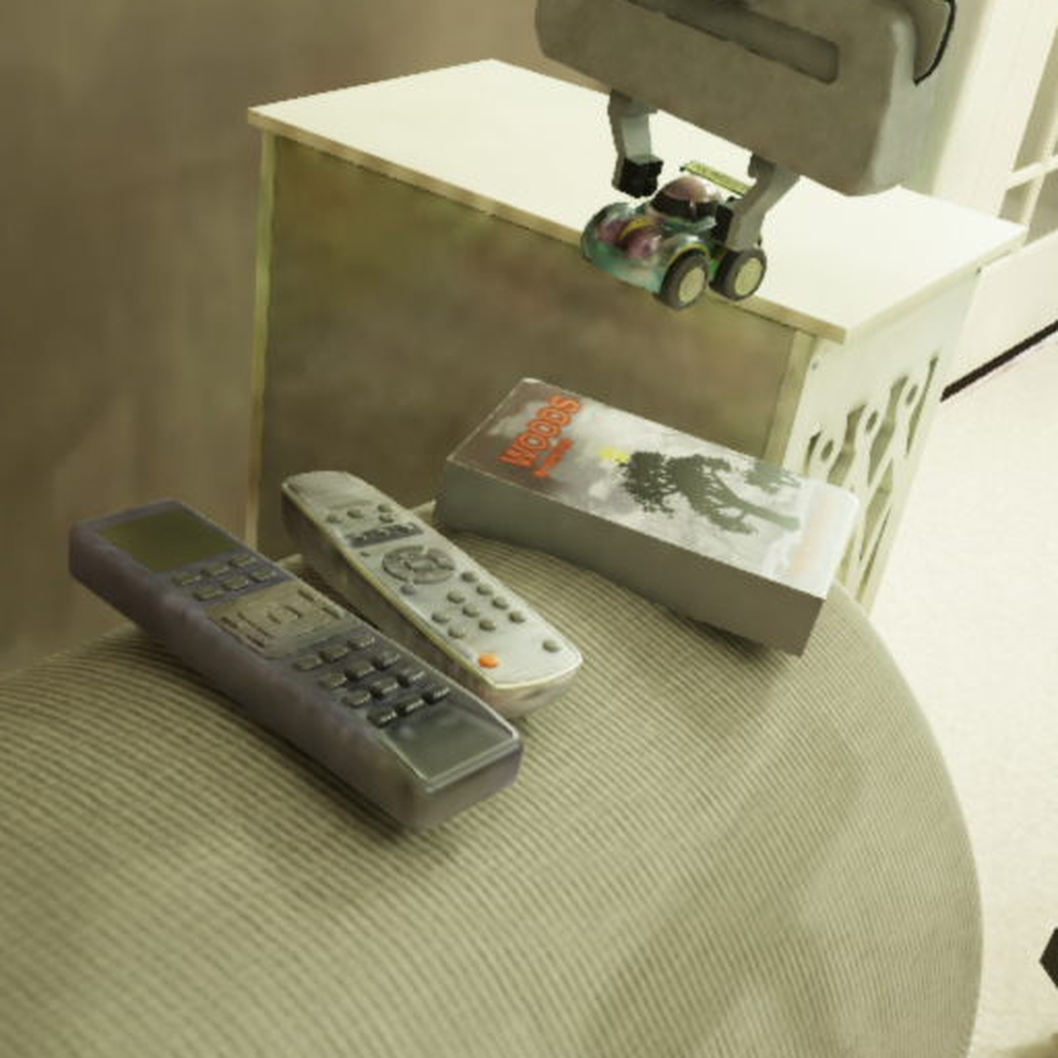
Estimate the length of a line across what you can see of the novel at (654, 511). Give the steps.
Physical size ≈ 17.0 cm
Edges: (465, 442), (832, 577)
Apparent size = √((832 − 465)² + (577 − 442)²) = 391 px
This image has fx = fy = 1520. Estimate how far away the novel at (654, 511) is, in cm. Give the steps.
Distance from the camera = focal length × physical size / apparent size = 1520 × 17.0 / 391 = 66.1 cm
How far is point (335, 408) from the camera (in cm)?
101.6
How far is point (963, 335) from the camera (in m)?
2.466
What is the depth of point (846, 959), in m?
0.623
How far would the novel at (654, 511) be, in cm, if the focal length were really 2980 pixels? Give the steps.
Distance from the camera = focal length × physical size / apparent size = 2980 × 17.0 / 391 = 129.6 cm
